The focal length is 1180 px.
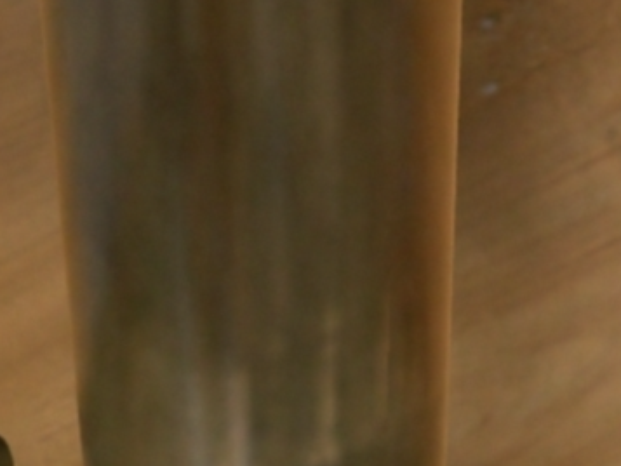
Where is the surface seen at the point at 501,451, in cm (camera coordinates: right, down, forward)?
(2.7, 3.0, 16.3)

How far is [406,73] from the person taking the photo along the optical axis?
68 millimetres

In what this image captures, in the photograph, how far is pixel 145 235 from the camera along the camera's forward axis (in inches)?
2.73

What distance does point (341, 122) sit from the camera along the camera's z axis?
0.07 m

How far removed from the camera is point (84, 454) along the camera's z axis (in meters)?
0.08

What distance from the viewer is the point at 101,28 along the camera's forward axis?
6.6 centimetres

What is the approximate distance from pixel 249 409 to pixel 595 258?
0.09 meters

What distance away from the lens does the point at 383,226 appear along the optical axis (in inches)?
2.77

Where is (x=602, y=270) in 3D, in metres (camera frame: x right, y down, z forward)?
(0.037, 0.005, 0.148)

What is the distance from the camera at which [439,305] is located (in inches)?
3.04

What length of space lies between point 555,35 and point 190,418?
0.08 m

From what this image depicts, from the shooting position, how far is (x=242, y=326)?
0.07 m

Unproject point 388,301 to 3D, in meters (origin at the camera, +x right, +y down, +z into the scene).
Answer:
(0.005, 0.004, 0.072)

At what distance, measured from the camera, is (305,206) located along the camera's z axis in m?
0.07
